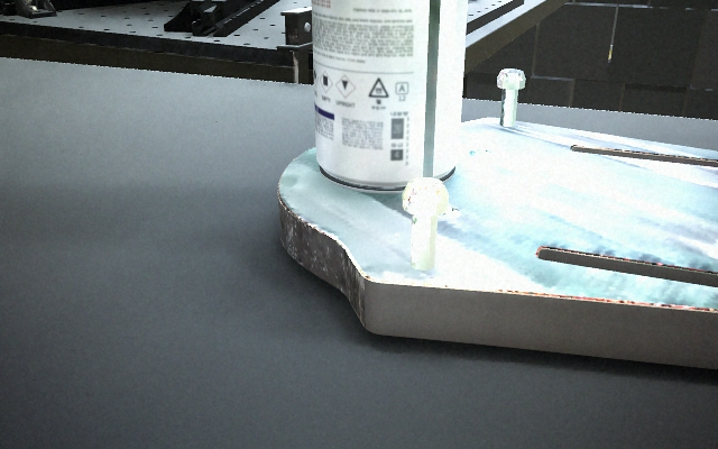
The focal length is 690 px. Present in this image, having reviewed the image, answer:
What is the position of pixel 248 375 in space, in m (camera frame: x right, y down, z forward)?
(-0.032, 0.044, 0.201)

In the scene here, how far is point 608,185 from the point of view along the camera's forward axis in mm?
278

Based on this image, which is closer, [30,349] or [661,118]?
[30,349]

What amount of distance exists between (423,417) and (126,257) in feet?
0.46

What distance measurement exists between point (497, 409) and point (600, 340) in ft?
0.14

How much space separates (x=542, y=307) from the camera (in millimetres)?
204

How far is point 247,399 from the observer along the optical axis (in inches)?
7.53

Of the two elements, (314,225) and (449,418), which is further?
(314,225)

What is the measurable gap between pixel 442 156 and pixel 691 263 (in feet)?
0.32

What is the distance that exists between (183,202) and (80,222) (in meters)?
0.04

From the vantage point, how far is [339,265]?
0.24m

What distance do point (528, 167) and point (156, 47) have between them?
410 mm

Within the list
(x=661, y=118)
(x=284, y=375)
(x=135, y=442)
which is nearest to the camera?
(x=135, y=442)

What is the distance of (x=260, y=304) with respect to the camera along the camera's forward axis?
0.24 m

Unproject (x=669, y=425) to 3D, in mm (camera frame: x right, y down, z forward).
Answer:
(81, 53, 181)

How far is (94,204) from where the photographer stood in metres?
0.31

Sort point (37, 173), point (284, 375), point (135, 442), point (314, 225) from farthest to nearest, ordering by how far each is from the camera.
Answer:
point (37, 173) > point (314, 225) > point (284, 375) > point (135, 442)

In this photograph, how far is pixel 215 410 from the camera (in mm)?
187

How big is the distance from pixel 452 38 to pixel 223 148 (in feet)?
0.57

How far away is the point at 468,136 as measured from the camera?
1.107 ft

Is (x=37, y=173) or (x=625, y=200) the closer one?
(x=625, y=200)

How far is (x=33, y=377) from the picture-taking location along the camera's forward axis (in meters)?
0.20

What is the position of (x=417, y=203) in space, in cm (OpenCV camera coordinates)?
(1.7, -0.6, 20.3)
